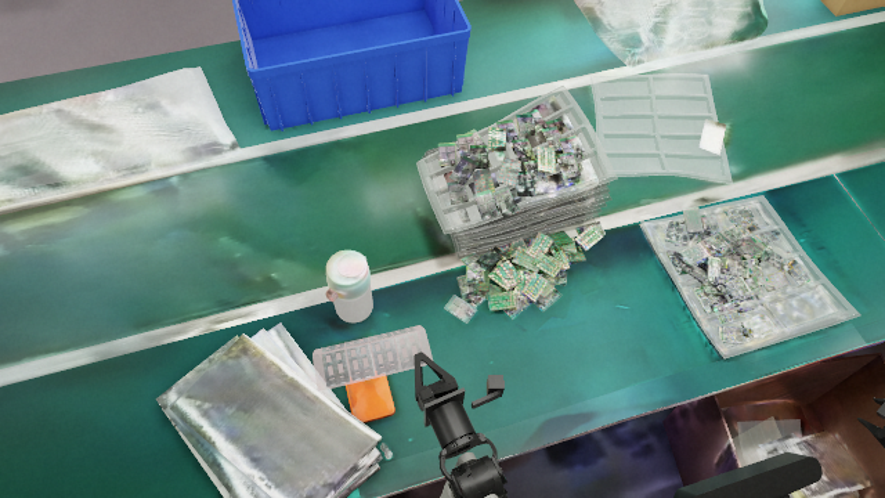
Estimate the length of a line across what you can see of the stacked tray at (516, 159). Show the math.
Physical size ≈ 42.5 cm
Edges: (431, 206), (594, 130)
Apparent size = √((594 - 431)² + (206 - 130)²) = 180 px
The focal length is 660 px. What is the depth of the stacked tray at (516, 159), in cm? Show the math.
Distance from the camera = focal length · physical size / apparent size = 660 · 42.5 / 180 = 155.8 cm
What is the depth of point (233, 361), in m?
1.360
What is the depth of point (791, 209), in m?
1.660
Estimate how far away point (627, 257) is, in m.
1.571
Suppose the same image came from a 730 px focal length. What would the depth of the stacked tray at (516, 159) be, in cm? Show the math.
Distance from the camera = focal length · physical size / apparent size = 730 · 42.5 / 180 = 172.4 cm
